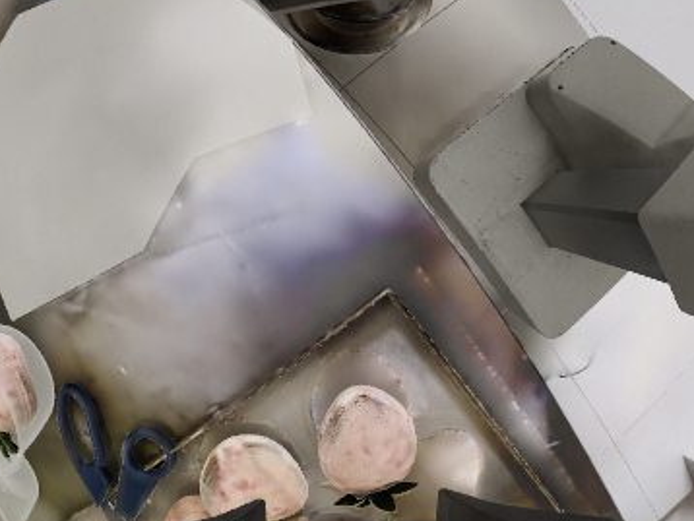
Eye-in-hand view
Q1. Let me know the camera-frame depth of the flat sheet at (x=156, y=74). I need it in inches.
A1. 7.7 inches.

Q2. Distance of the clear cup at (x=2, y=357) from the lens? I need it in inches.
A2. 7.3 inches.

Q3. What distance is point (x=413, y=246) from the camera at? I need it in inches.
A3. 8.6 inches.

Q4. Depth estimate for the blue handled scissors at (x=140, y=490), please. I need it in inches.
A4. 8.7 inches.

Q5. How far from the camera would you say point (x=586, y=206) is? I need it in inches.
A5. 22.7 inches.

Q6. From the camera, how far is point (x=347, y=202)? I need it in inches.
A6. 8.4 inches.

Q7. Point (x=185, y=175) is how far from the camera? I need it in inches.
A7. 8.3 inches.

